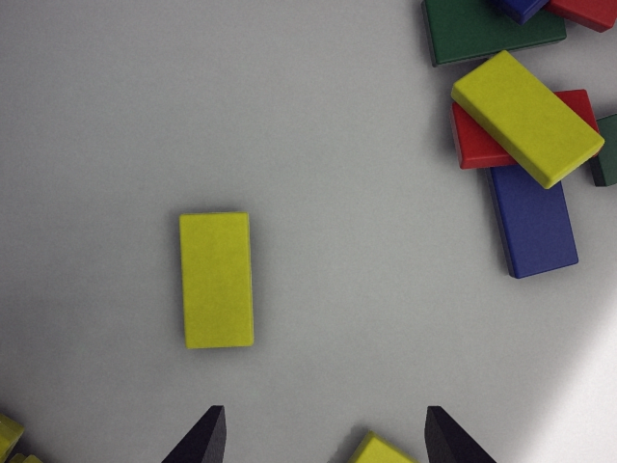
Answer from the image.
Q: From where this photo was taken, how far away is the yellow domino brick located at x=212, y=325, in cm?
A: About 19.4 cm from the camera.
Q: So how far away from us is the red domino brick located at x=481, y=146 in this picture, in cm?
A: About 18.8 cm.
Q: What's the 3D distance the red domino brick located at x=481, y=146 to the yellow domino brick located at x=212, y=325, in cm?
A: About 9.9 cm.
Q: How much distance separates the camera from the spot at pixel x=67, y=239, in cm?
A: Depth: 19.8 cm.
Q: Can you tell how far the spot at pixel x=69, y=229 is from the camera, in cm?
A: Roughly 19.8 cm from the viewpoint.
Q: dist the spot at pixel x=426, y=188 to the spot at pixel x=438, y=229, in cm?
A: Roughly 1.4 cm in a straight line.
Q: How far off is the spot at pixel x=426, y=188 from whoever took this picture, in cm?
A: It's roughly 20.2 cm from the lens.
